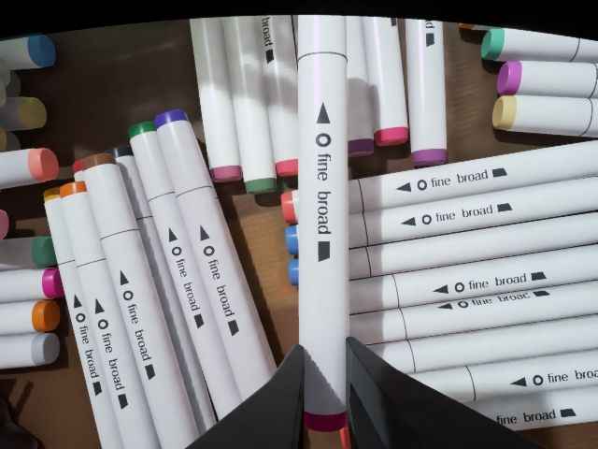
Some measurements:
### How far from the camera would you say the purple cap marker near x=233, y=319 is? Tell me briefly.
Close to 16.1cm.

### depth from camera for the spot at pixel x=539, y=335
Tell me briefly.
Estimated at 16.5cm.

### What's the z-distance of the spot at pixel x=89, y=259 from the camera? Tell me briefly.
Depth: 16.6cm.

